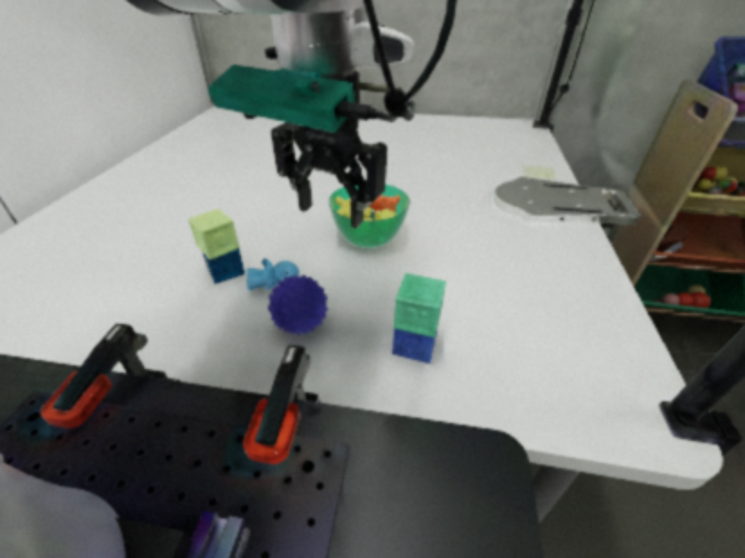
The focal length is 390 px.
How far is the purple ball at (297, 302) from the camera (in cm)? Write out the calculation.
Actual size ≈ 8.2 cm
Edge pixels: (297, 275), (297, 334)
Apparent size = 334 − 275 = 59 px
Distance from the camera = focal length × actual size ÷ apparent size = 390 × 8.2 ÷ 59 = 54.2 cm
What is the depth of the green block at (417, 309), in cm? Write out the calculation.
Actual size ≈ 7.3 cm
Edge pixels: (413, 332), (424, 277)
Apparent size = √((424 − 413)² + (332 − 277)²) = 56 px
Distance from the camera = focal length × actual size ÷ apparent size = 390 × 7.3 ÷ 56 = 50.8 cm
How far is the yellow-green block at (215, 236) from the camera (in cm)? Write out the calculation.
Actual size ≈ 7.5 cm
Edge pixels: (207, 212), (222, 255)
Apparent size = √((222 − 207)² + (255 − 212)²) = 46 px
Distance from the camera = focal length × actual size ÷ apparent size = 390 × 7.5 ÷ 46 = 63.6 cm
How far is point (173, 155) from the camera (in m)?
1.11
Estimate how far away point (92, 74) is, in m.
0.96
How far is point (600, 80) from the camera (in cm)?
130.7
